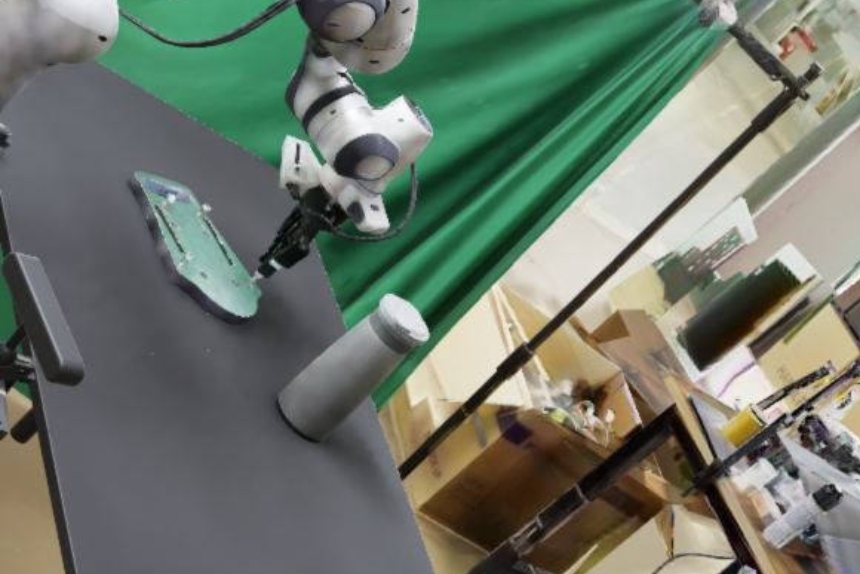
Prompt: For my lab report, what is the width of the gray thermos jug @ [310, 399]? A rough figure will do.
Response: 9 cm.

